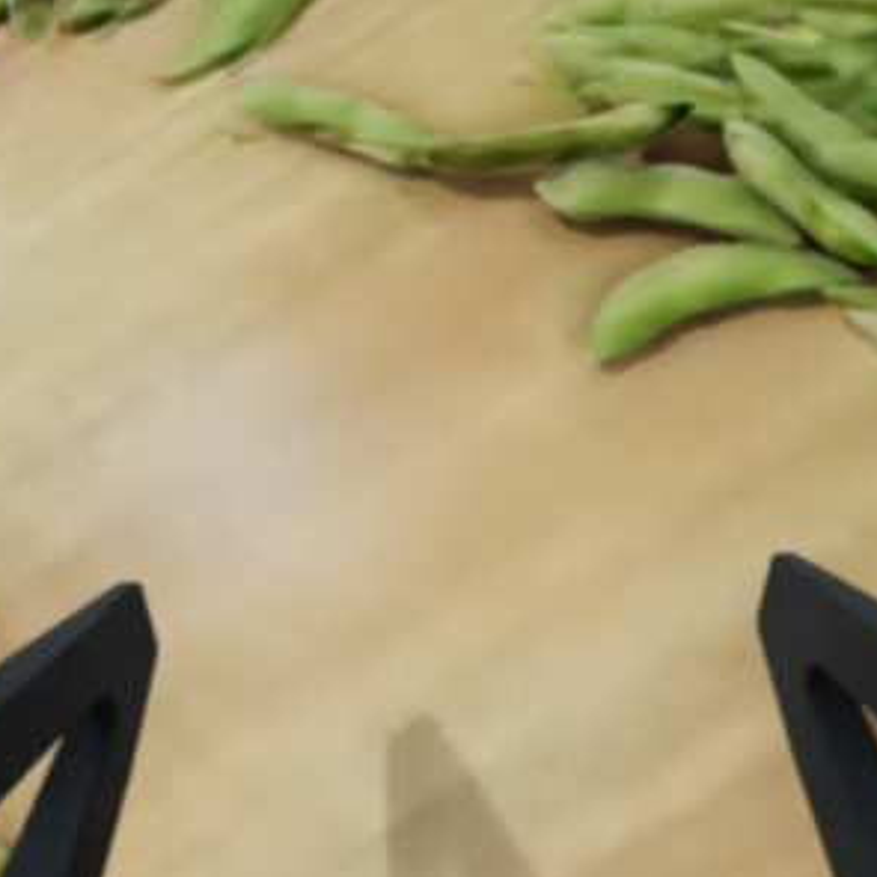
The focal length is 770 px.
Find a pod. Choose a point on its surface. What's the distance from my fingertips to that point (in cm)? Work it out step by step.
Where the fingertips would meet: pixel (453, 601), depth ≈ 11.2 cm
Pod: pixel (735, 263), depth ≈ 16.7 cm
Forward = object depth - fingertip depth = 16.7 - 11.2 = 5.5 cm
Right of the fingertips ≈ 6.2 cm
Down from the fingertips ≈ -5.8 cm
Straight-line distance = sqrt(forward^2 + right^2 + down^2) = sqrt(5.5^2 + 6.2^2 + (-5.8)^2) = 10.1 cm
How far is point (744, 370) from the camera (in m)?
0.167
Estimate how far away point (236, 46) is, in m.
0.221
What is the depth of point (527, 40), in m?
0.210
